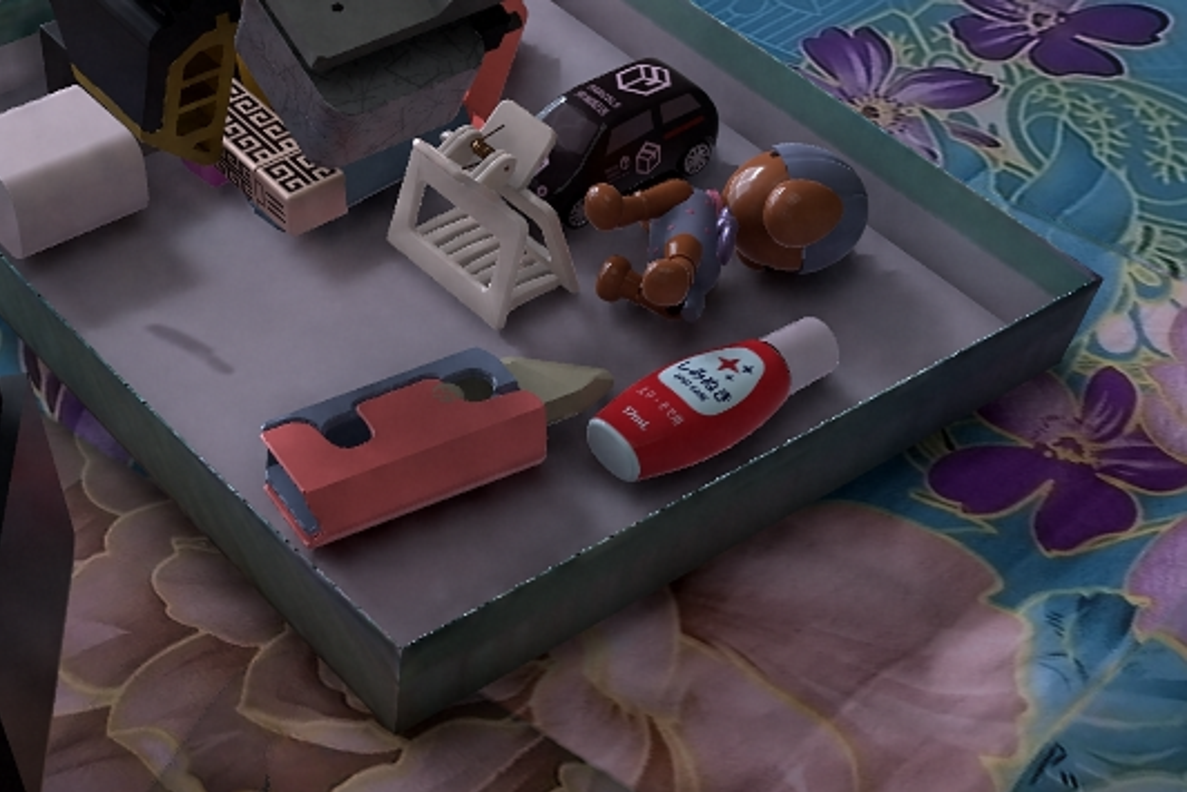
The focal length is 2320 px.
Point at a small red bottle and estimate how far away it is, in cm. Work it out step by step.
Location: (652, 416)
Edges: (598, 457), (785, 363)
Size in pixels = √((785 − 598)² + (457 − 363)²) = 209 px
Physical size ≈ 5.8 cm
Distance from the camera = focal length × physical size ÷ size in pixels = 2320 × 5.8 ÷ 209 = 64.4 cm
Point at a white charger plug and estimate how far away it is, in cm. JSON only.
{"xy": [41, 168], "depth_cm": 66.1}
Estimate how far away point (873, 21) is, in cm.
77.3
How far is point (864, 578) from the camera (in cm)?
59.1
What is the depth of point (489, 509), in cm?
60.3
